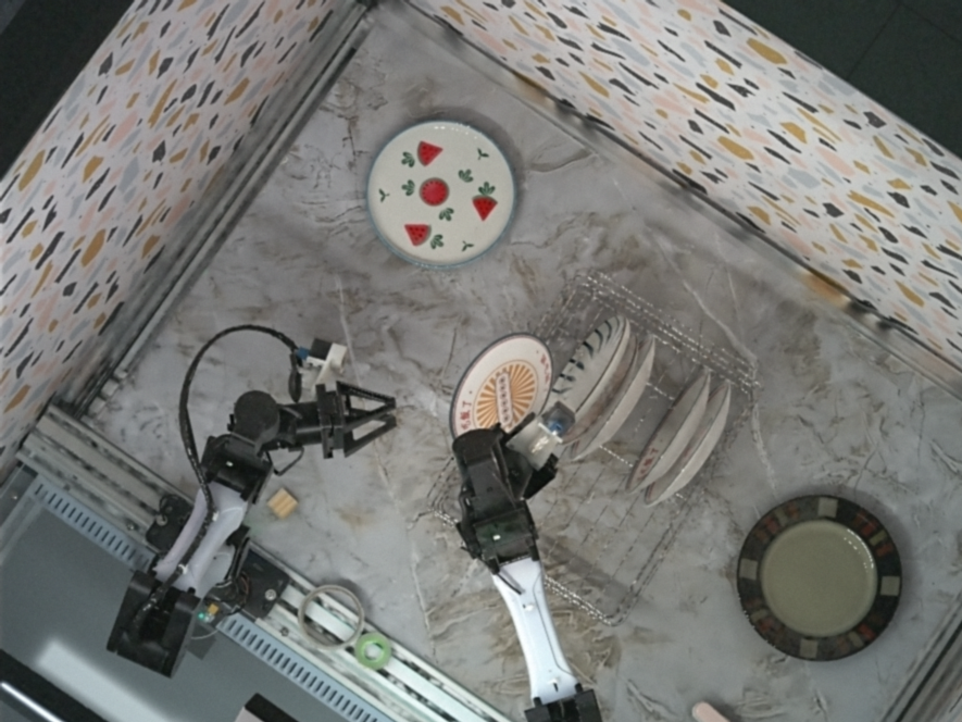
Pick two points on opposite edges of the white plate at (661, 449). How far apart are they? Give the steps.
Physical size ≈ 18.2 cm
Edge pixels: (633, 493), (709, 379)
Apparent size = sqrt((709 - 633)^2 + (493 - 379)^2) = 137 px
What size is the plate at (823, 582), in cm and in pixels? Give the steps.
Physical size ≈ 22.6 cm
Edge pixels: (760, 518), (878, 637)
Apparent size = sqrt((878 - 760)^2 + (637 - 518)^2) = 168 px
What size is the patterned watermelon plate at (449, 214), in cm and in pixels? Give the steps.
Physical size ≈ 20.8 cm
Edge pixels: (365, 194), (516, 194)
Apparent size = 516 - 365 = 151 px
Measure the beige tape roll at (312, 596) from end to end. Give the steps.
Physical size ≈ 9.0 cm
Edge pixels: (330, 584), (330, 652)
Apparent size = 652 - 584 = 68 px
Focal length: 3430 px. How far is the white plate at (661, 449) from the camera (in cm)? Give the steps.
Depth = focal length * physical size / apparent size = 3430 * 18.2 / 137 = 455.7 cm
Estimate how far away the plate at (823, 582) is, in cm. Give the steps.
Depth = focal length * physical size / apparent size = 3430 * 22.6 / 168 = 461.4 cm
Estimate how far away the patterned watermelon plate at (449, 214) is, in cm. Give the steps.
Depth = focal length * physical size / apparent size = 3430 * 20.8 / 151 = 472.5 cm
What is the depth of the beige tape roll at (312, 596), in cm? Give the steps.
Depth = focal length * physical size / apparent size = 3430 * 9.0 / 68 = 454.0 cm
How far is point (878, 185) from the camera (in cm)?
415.7
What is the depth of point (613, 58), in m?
4.372
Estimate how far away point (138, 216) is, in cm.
452.9
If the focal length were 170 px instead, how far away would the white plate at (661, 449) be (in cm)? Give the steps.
Depth = focal length * physical size / apparent size = 170 * 18.2 / 137 = 22.6 cm
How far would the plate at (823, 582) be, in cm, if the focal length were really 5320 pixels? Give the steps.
Depth = focal length * physical size / apparent size = 5320 * 22.6 / 168 = 715.7 cm
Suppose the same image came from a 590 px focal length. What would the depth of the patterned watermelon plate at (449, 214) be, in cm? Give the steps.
Depth = focal length * physical size / apparent size = 590 * 20.8 / 151 = 81.3 cm
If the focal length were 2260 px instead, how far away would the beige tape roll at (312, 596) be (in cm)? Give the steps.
Depth = focal length * physical size / apparent size = 2260 * 9.0 / 68 = 299.1 cm
